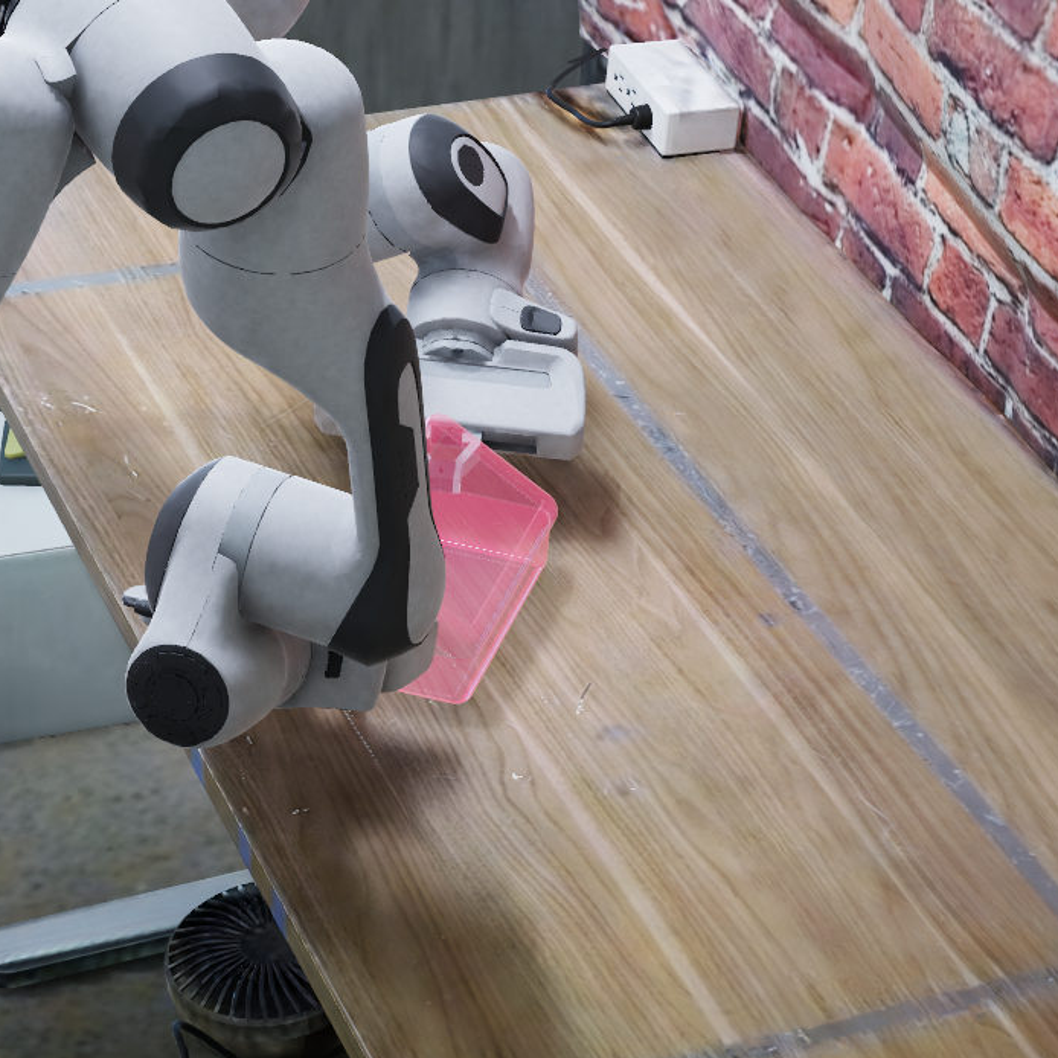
the white power socket box distance to camera (m):
3.2
